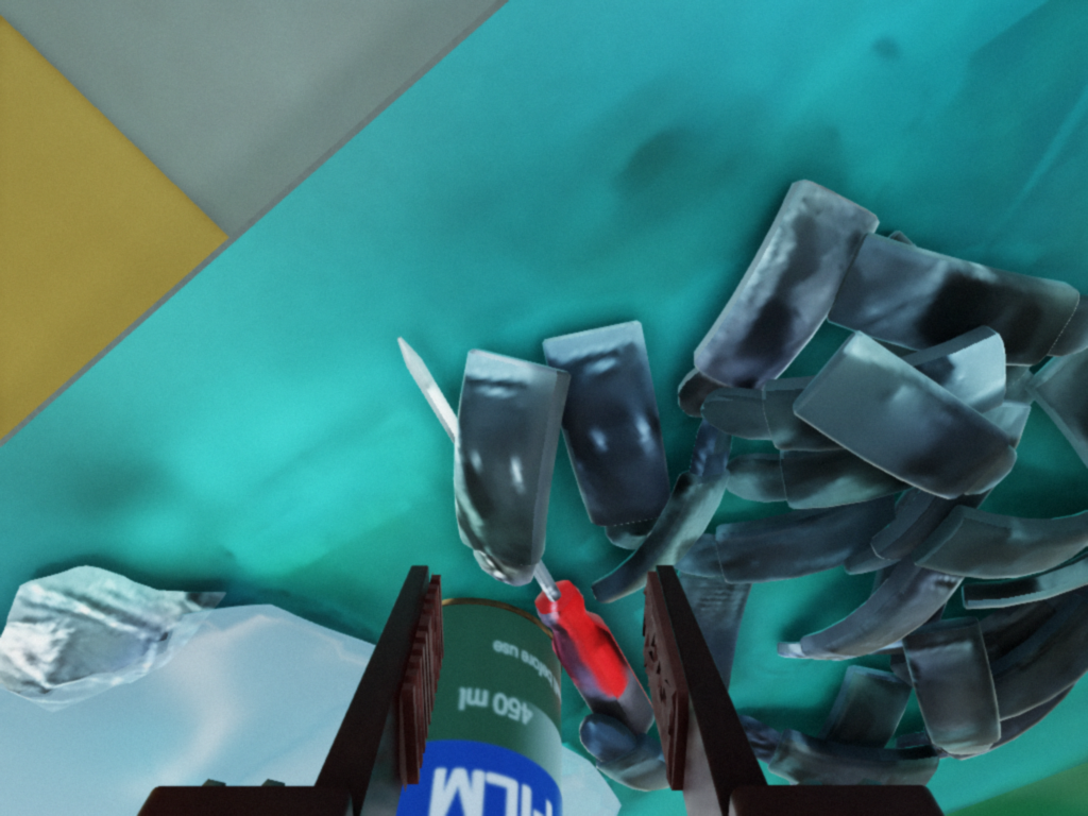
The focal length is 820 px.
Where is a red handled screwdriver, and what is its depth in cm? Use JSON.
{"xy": [578, 638], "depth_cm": 28.1}
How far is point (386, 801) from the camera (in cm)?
13.3
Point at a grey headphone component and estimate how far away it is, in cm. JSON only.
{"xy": [487, 447], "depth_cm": 23.4}
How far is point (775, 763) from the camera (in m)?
0.32
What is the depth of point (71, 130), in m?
0.86
